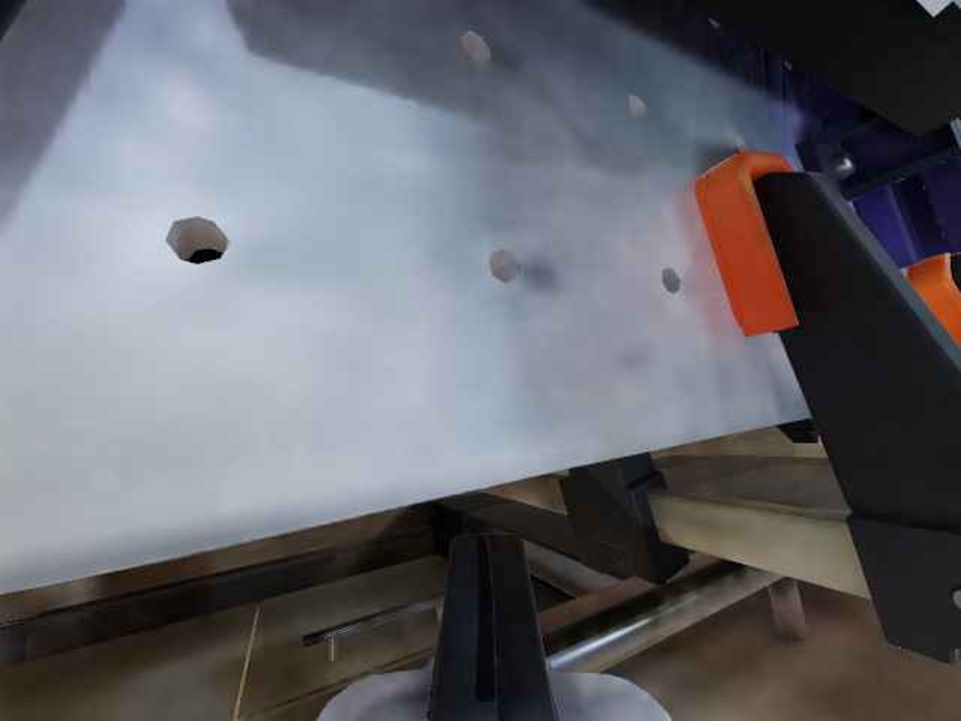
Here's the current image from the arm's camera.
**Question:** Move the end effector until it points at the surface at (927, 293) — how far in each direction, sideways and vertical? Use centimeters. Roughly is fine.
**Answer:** 16 centimetres right, then 6 centimetres up

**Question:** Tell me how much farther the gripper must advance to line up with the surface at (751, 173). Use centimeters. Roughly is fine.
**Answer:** 2 centimetres

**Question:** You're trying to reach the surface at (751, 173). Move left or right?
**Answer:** Right

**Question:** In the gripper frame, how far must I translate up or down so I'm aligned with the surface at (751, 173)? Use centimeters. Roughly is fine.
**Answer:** 8 centimetres up

